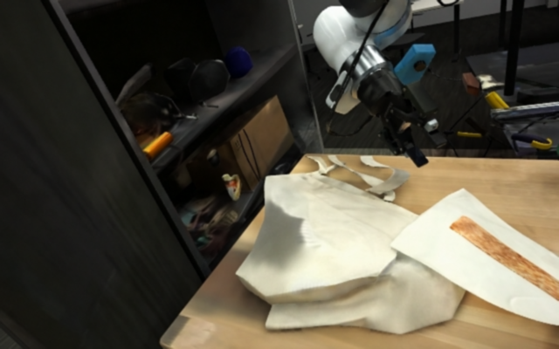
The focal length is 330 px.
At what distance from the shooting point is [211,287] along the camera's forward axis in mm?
600

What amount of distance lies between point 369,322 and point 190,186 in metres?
1.171

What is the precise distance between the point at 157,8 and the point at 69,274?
1127mm

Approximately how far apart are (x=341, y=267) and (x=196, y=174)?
3.352ft

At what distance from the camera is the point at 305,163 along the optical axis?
0.899 metres

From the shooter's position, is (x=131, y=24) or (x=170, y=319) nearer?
(x=170, y=319)

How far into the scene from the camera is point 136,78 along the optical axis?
892 mm

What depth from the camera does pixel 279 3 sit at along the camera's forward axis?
4.545 feet

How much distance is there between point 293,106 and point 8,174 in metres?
1.265

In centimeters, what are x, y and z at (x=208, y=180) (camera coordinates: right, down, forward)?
(-29.7, 2.4, 137.5)

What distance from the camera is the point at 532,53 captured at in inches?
55.51

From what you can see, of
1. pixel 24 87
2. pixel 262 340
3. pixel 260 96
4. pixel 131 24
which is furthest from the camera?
pixel 260 96

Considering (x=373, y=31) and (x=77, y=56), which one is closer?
(x=373, y=31)

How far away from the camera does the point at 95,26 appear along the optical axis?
113.1 centimetres

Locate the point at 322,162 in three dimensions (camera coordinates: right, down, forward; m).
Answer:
(0.106, -0.029, 0.804)

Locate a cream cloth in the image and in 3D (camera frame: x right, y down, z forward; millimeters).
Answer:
(335,244), at (86, 107, 501)

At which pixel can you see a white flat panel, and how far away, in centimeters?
[486,270], 42.0 centimeters

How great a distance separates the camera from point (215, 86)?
1.169 m

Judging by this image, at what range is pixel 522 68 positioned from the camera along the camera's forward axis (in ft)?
4.152
